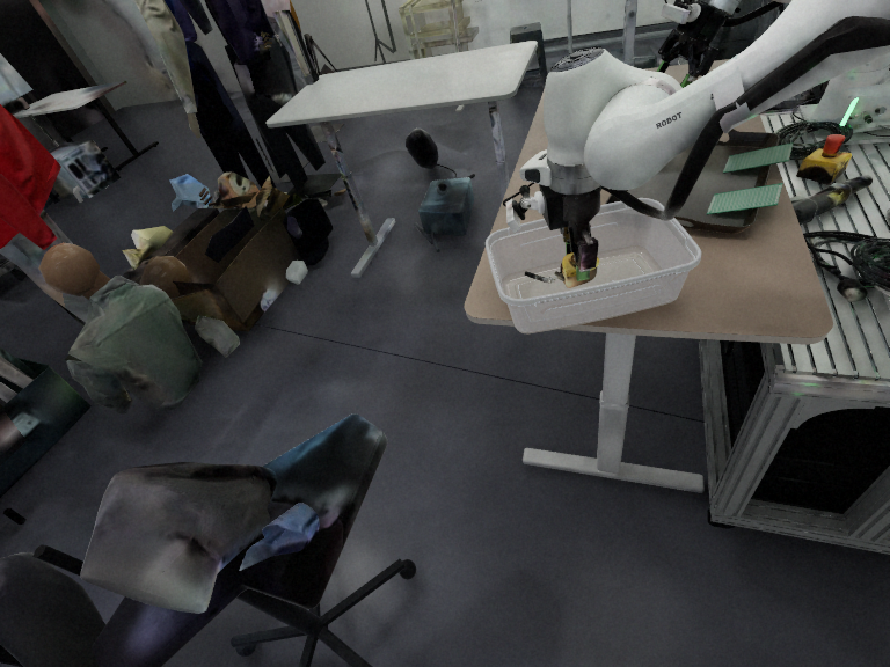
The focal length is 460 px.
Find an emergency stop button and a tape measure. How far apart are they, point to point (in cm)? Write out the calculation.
Emergency stop button: pixel (829, 158), depth ~ 113.6 cm
Tape measure: pixel (563, 276), depth ~ 83.2 cm
Gap in the image plane ~ 80.9 cm
Depth gap = 113.6 - 83.2 = 30.4 cm
Distance = sqrt(gap in the image plane**2 + depth gap**2) = sqrt(80.9**2 + 30.4**2) = 86.4 cm
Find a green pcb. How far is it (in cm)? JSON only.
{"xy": [720, 204], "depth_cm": 95.0}
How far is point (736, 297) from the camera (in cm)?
78.7
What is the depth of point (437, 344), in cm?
210.1
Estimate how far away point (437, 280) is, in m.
2.423
